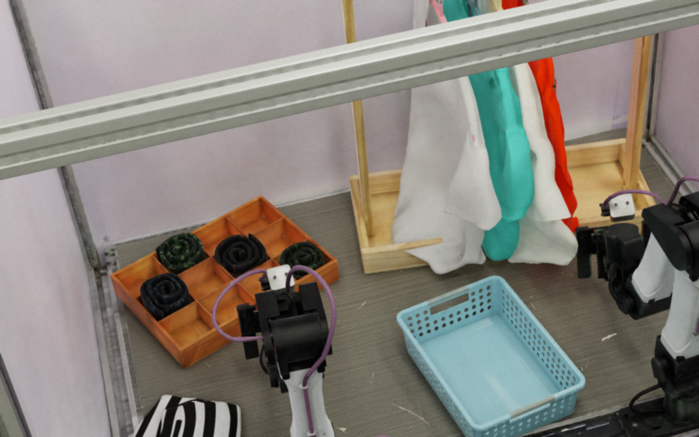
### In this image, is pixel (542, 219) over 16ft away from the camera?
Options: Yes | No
No

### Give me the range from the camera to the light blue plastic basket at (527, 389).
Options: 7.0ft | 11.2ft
7.0ft

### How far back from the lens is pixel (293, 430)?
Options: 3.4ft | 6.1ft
6.1ft

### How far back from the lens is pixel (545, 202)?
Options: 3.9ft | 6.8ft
6.8ft

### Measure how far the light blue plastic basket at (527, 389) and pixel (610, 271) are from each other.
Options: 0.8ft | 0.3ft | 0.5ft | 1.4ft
0.8ft

